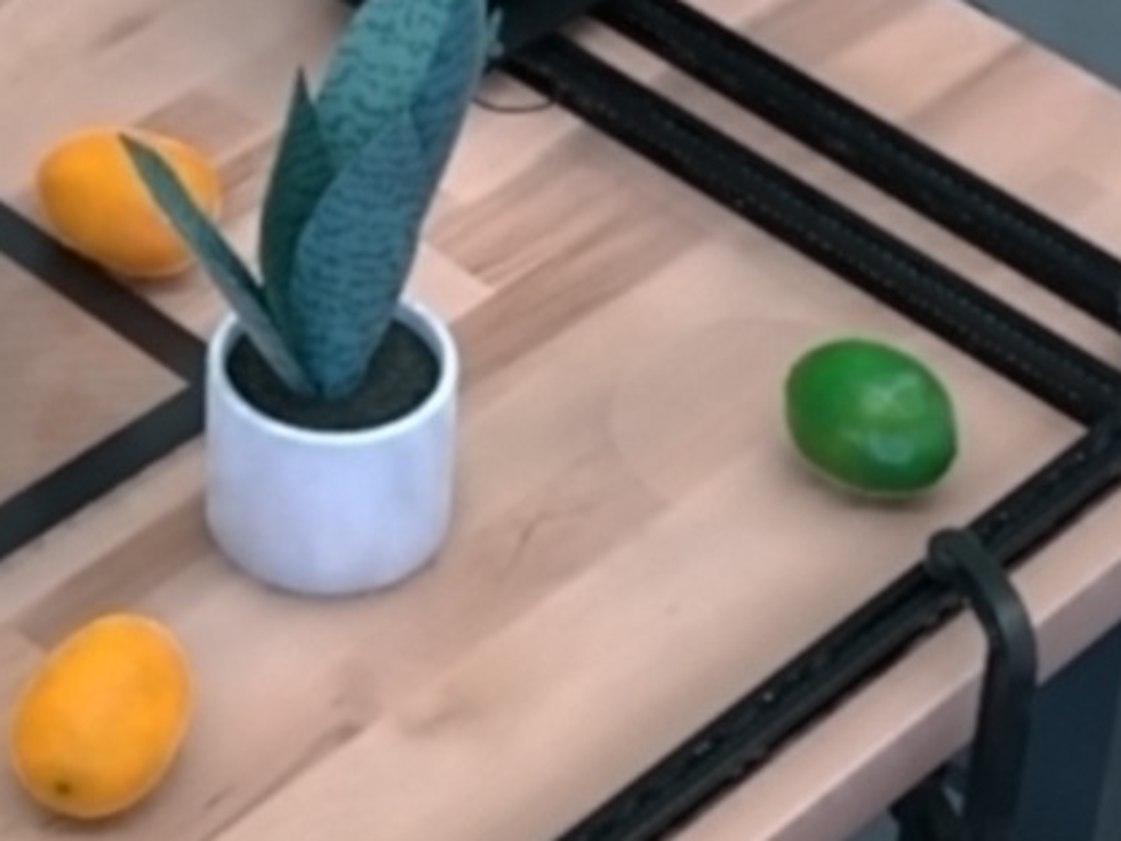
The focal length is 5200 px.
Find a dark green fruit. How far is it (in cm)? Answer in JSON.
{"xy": [906, 432], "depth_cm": 198.4}
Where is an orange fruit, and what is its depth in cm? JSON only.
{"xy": [106, 672], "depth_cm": 185.0}
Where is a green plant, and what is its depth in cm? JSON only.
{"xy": [330, 332], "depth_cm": 190.5}
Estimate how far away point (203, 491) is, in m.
2.004
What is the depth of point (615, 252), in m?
2.119
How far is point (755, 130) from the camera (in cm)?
218.0
